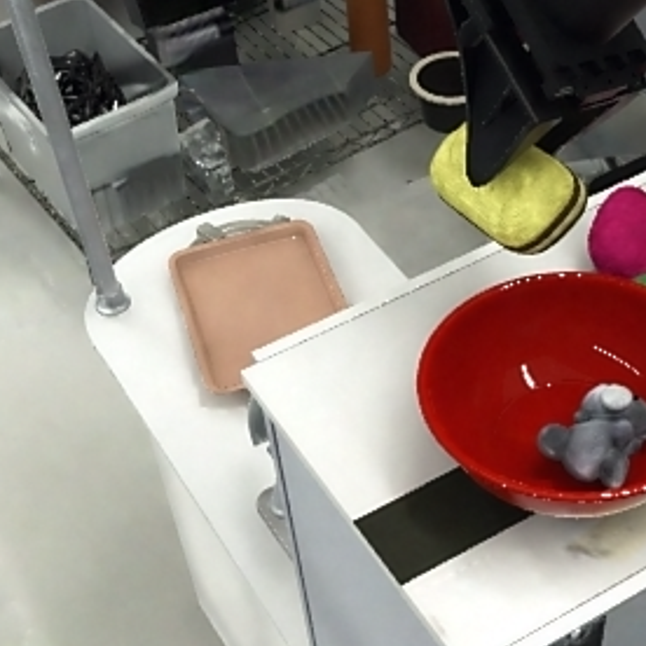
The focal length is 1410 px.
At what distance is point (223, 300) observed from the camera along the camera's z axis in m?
1.389

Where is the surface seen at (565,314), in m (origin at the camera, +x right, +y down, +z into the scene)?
(0.134, -0.005, 0.774)

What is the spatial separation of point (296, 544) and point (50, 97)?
50.6 centimetres

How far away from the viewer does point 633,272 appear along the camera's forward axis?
2.644ft

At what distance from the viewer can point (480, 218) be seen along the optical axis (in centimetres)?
75.3

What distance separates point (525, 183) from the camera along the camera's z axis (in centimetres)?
73.9

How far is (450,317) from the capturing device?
0.750m

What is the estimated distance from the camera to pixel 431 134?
2.300 m

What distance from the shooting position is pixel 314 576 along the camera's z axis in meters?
0.928

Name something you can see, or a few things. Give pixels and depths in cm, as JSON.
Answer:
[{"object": "small grey plush animal", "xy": [588, 459], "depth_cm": 70.9}]

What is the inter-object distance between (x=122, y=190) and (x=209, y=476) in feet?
2.606

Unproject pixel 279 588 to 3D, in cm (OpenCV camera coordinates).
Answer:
(-3.5, 21.8, 115.2)

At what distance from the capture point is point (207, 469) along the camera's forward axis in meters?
1.252
